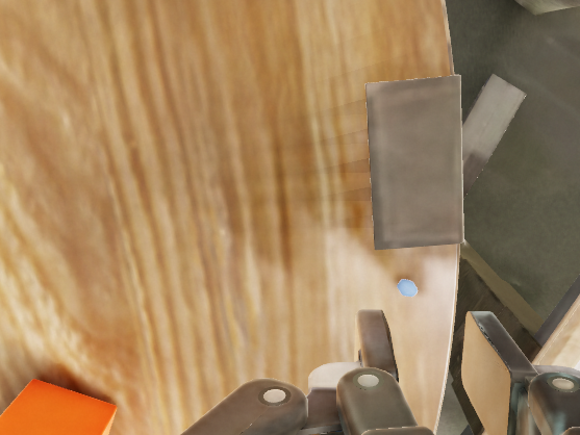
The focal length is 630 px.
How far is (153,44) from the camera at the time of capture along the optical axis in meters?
0.183

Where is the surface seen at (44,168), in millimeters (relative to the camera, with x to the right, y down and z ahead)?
(-75, -15, 193)

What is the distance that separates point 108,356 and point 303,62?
0.373ft

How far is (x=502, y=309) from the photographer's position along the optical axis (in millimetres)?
619

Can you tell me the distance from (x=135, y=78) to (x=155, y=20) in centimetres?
1.8

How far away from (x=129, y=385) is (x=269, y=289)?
58 millimetres

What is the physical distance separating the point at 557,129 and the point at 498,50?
0.630 feet

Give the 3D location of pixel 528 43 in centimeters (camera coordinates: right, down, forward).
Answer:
(44.2, -32.3, 115.0)

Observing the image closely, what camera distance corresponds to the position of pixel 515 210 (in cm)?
123.0

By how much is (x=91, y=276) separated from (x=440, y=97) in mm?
122

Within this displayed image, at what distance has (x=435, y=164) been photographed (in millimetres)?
187

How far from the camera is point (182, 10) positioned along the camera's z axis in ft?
0.591

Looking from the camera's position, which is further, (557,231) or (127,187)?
(557,231)

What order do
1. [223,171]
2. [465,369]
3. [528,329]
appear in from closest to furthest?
[465,369] < [223,171] < [528,329]

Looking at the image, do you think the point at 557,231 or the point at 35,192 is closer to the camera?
the point at 35,192

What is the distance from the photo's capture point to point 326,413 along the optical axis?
0.397 ft

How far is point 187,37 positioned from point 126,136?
0.115 ft

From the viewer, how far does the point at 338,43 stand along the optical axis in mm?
181

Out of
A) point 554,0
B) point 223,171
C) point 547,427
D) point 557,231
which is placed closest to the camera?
point 547,427

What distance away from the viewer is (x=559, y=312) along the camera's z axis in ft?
1.746

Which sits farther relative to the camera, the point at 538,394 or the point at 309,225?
the point at 309,225

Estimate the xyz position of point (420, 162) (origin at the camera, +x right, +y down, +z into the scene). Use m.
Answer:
(0.039, -0.016, 0.187)

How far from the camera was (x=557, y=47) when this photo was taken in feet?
3.773
